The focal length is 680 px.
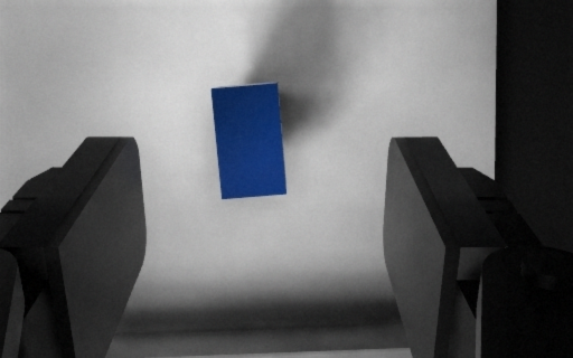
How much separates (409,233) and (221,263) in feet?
0.243

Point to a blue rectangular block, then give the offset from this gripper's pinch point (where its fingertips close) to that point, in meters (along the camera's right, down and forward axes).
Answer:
[261,125], offset (-0.001, -0.014, 0.021)

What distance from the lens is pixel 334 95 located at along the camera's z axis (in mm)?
150

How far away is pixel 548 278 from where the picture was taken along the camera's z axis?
0.201 feet

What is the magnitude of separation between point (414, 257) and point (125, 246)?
0.042 meters

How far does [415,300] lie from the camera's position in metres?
0.086

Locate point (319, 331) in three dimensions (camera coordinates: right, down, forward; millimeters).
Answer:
(8, 35, 156)

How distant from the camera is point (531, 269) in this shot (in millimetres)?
62

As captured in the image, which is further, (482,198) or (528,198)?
(528,198)

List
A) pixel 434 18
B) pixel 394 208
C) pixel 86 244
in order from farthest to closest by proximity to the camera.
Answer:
1. pixel 434 18
2. pixel 394 208
3. pixel 86 244

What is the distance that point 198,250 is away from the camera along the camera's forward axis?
15.6cm

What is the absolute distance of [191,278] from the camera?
157mm

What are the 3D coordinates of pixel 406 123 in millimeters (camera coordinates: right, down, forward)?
(27, -12, 151)

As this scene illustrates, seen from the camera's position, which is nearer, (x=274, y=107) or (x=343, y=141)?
(x=274, y=107)

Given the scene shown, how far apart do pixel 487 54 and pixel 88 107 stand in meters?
0.089

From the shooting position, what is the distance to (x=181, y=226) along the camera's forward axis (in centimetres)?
15.5

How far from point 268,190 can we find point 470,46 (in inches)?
2.29

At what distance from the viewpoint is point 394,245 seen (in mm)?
102
